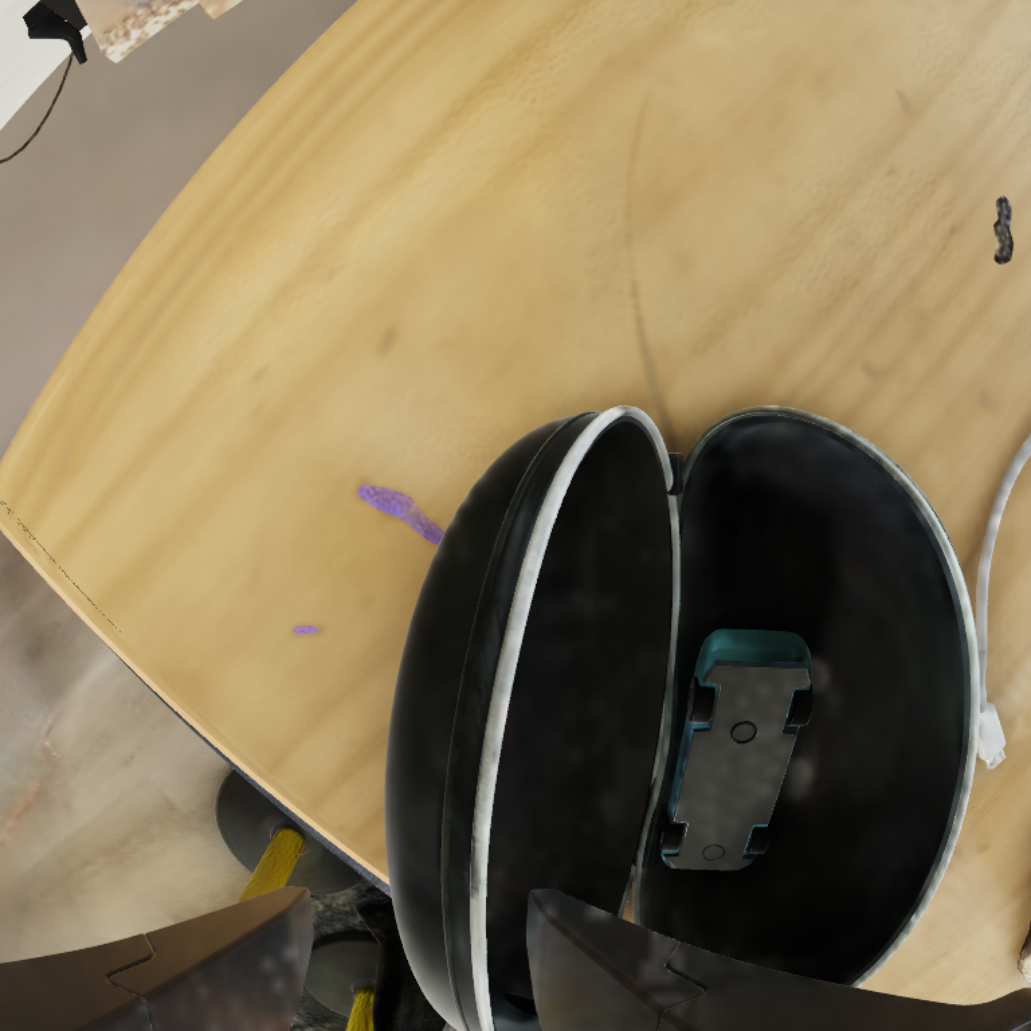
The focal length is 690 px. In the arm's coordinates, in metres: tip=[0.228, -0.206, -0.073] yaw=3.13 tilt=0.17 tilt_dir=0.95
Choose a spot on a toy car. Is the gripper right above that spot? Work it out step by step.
Toy car: at (730, 689)
Where the gripper would land: (425, 876)
Error right in the image ~ 0.062 m
Error up in the image ~ 0.017 m
Image right, in the arm's axes = (cos(yaw), sin(yaw)) = (cos(3.13), sin(3.13)) = (-1.000, 0.012)
Image up, in the arm's axes = (-sin(yaw), cos(yaw)) = (-0.012, -1.000)
Move = error right * image right + error up * image up = 0.062 * (-1.000, 0.012) + 0.017 * (-0.012, -1.000) = (-0.062, -0.016) m
New position = tip + move = (0.228, -0.206) + (-0.062, -0.016) = (0.166, -0.222) m
Length of the move = sqrt((-0.062)**2 + (-0.016)**2) = 0.064 m
Lined up (within 0.02 m)? 0.064 >= 0.02, so no
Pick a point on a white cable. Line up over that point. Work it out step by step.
White cable: at (987, 737)
Where the gripper would land: (425, 876)
Error right in the image ~ 0.155 m
Error up in the image ~ -0.011 m, after correcting for the viewing angle (in raw pixels, the point is above the landing spot)
Image right, in the arm's axes = (cos(yaw), sin(yaw)) = (cos(3.13), sin(3.13)) = (-1.000, 0.012)
Image up, in the arm's axes = (-sin(yaw), cos(yaw)) = (-0.012, -1.000)
Move = error right * image right + error up * image up = 0.155 * (-1.000, 0.012) + (-0.011) * (-0.012, -1.000) = (-0.155, 0.013) m
New position = tip + move = (0.228, -0.206) + (-0.155, 0.013) = (0.073, -0.193) m
Length of the move = sqrt((-0.155)**2 + 0.013**2) = 0.156 m
Lined up before the move (within 0.02 m)? 0.156 >= 0.02, so no
